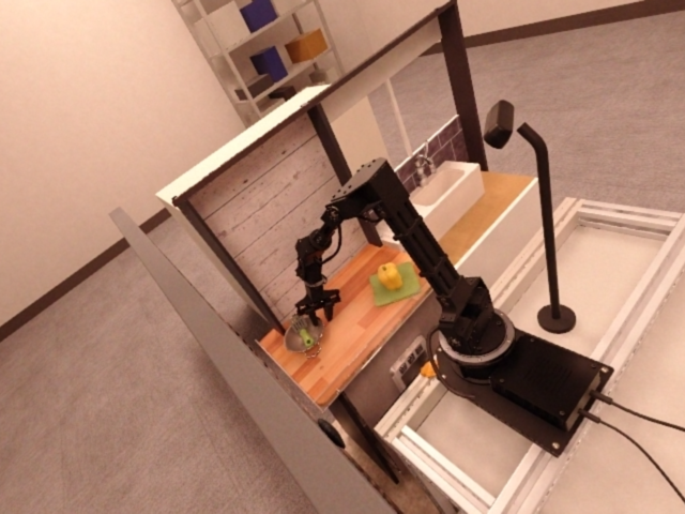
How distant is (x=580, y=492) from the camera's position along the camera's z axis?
505 millimetres

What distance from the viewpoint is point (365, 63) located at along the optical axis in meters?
0.794

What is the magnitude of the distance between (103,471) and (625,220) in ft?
6.446

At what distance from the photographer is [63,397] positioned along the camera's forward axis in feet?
6.500

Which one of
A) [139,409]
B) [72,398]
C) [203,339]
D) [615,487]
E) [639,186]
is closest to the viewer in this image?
[615,487]

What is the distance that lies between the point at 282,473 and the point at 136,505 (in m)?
0.599

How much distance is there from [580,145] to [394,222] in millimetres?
1789

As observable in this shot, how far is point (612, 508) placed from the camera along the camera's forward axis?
48.2 centimetres

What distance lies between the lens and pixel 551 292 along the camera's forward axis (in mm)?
641

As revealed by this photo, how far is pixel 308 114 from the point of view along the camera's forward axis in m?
0.788

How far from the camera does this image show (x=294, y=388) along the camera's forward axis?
56.13 inches

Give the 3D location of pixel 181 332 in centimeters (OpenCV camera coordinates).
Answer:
(-88.8, 41.4, 199.5)

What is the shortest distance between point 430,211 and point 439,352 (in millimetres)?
429

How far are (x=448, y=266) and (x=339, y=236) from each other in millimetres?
174

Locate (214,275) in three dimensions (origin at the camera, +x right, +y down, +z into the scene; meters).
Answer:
(-0.811, 0.118, 2.304)

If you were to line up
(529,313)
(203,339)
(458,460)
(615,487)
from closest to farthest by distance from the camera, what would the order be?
(615,487)
(458,460)
(203,339)
(529,313)

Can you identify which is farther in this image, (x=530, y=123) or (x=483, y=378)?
(x=530, y=123)

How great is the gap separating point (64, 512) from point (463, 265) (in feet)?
5.834

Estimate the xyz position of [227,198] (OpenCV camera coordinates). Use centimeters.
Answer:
(-23.2, -11.7, 73.4)

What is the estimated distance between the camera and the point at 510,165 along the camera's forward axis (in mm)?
1931

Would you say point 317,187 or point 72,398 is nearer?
point 317,187

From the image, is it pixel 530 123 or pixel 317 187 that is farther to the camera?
pixel 530 123

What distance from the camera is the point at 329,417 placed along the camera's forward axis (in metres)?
1.280
